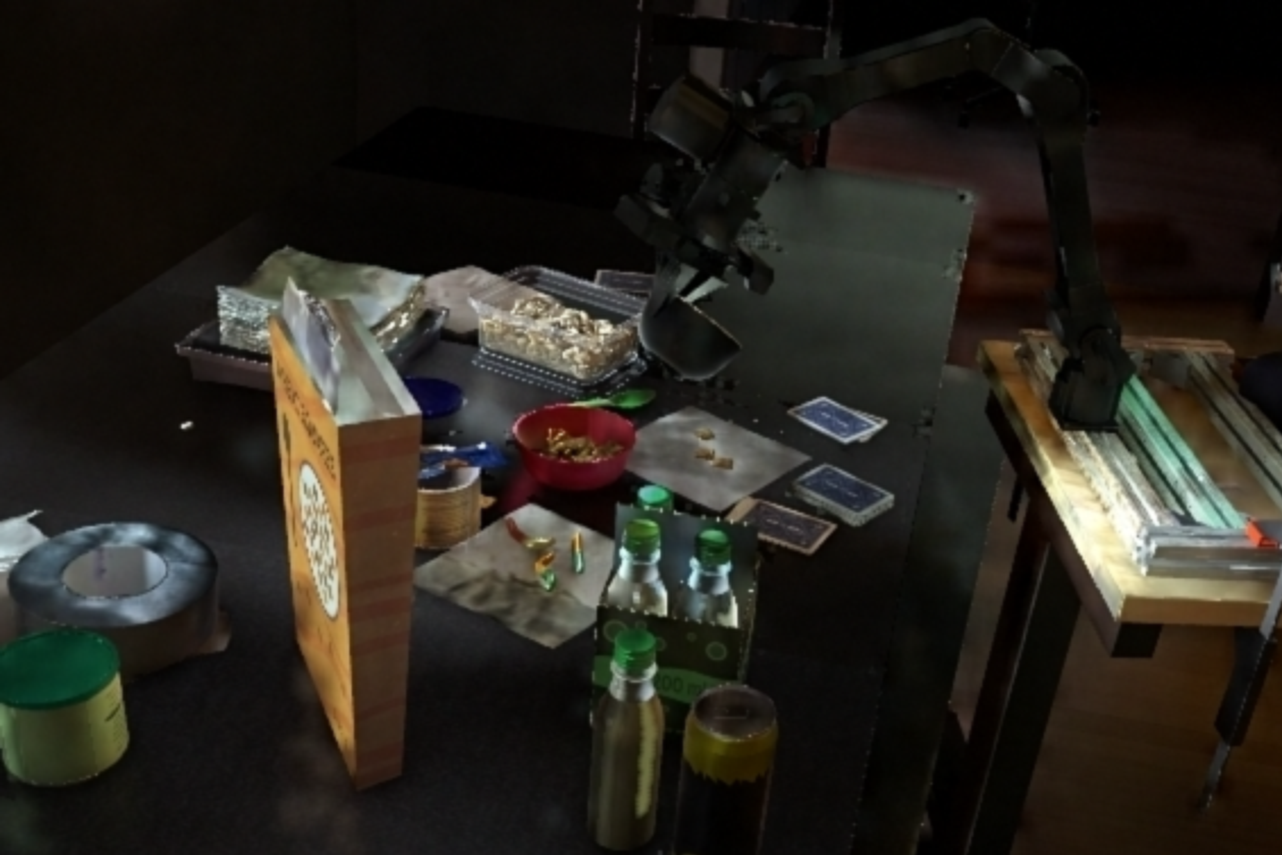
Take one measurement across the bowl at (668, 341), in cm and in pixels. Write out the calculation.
Real size ≈ 10.0 cm
Opposite edges: (642, 310), (720, 369)
Size in pixels = √((720 - 642)² + (369 - 310)²) = 98 px
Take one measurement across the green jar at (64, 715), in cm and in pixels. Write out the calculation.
Real size ≈ 11.3 cm
Opposite edges: (64, 628), (64, 786)
Size in pixels = 786 - 628 = 158 px
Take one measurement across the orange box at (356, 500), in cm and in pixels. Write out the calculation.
Real size ≈ 34.5 cm
Opposite edges: (339, 299), (381, 781)
Size in pixels = √((381 - 339)² + (781 - 299)²) = 484 px
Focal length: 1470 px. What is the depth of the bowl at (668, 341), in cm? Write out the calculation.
Distance from the camera = focal length · real size / size in pixels = 1470 · 10.0 / 98 = 150.0 cm
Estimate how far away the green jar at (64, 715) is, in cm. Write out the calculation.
Distance from the camera = focal length · real size / size in pixels = 1470 · 11.3 / 158 = 105.1 cm
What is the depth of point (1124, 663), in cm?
258.7
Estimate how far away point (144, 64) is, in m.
2.65
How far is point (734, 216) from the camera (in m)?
1.43
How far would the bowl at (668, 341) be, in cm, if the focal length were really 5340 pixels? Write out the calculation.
Distance from the camera = focal length · real size / size in pixels = 5340 · 10.0 / 98 = 544.9 cm
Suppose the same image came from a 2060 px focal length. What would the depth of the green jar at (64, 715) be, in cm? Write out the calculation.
Distance from the camera = focal length · real size / size in pixels = 2060 · 11.3 / 158 = 147.3 cm
